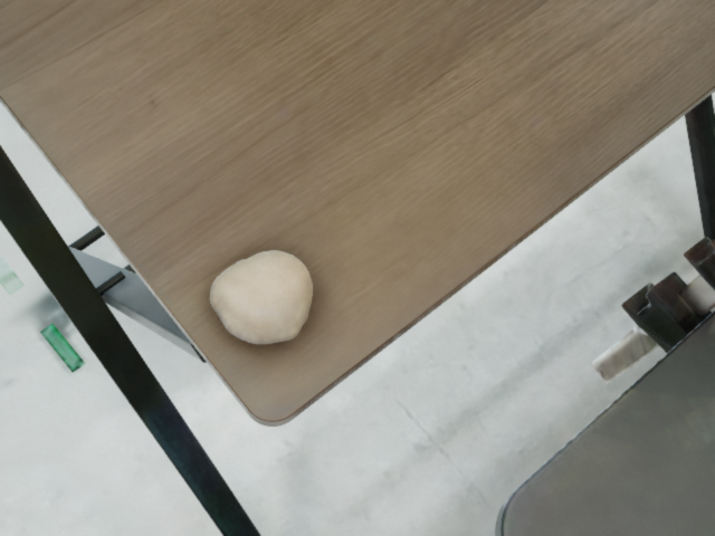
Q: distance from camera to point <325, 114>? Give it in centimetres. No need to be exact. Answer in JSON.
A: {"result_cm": 73}
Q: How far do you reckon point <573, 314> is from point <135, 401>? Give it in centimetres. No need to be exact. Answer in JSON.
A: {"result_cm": 60}
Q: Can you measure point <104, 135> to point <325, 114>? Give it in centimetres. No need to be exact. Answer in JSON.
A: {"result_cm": 13}
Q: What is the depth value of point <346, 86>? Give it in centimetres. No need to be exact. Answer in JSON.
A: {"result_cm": 74}
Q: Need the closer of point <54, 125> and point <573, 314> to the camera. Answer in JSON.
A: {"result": "point <54, 125>"}
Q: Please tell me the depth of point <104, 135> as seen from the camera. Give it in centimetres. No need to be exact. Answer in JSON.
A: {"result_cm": 72}
